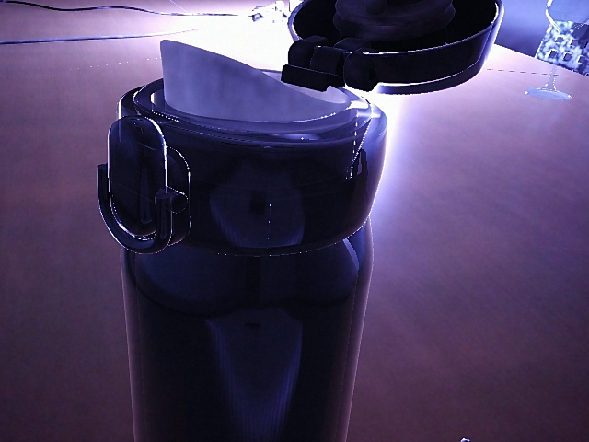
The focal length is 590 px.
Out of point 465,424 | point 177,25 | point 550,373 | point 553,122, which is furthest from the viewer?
point 177,25

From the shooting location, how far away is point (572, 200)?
63.2 cm

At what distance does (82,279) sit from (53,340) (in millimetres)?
71

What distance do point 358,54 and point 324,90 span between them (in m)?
0.014

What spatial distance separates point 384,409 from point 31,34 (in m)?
1.205

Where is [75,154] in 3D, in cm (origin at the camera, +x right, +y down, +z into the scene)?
(-24.3, -7.4, 65.1)

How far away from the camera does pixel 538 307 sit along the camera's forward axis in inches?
17.43

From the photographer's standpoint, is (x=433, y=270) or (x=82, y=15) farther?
(x=82, y=15)

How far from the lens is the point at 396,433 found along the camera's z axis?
0.321 meters

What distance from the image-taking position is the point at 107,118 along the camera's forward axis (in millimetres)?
772

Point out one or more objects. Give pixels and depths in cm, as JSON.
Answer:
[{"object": "stemmed glass", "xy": [564, 17], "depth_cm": 96.8}]

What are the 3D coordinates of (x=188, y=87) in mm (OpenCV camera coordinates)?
(-22, -27, 119)

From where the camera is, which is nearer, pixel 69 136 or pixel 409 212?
pixel 409 212

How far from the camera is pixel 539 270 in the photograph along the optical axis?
492 millimetres

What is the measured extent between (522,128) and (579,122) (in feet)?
0.378

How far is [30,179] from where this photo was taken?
58.3 centimetres

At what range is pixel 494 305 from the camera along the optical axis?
44.1 cm

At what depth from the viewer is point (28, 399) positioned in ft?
1.057
